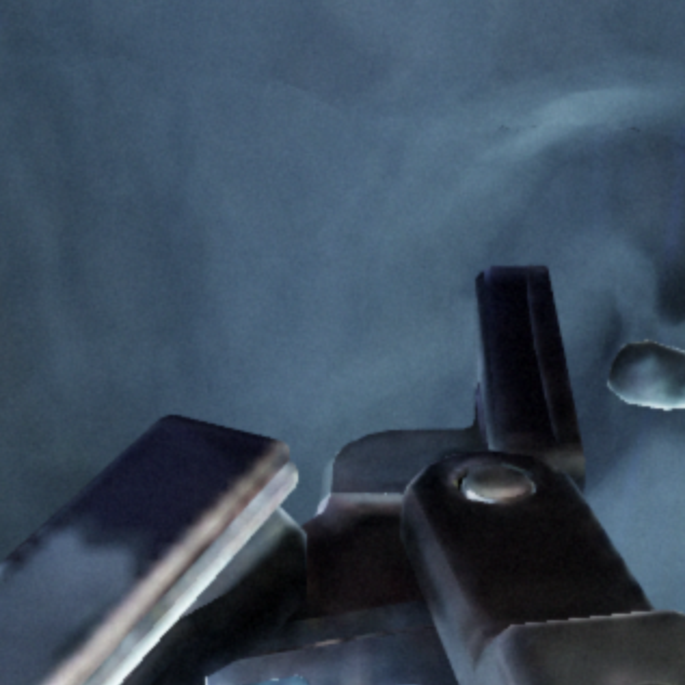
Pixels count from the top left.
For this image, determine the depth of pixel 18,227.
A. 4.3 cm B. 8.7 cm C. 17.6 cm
C
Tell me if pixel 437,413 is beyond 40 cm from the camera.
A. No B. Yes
A
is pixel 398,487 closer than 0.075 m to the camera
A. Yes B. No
B
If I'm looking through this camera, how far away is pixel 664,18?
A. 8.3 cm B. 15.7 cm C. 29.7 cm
B
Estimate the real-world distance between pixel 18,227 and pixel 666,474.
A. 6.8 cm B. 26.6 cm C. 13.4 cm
A
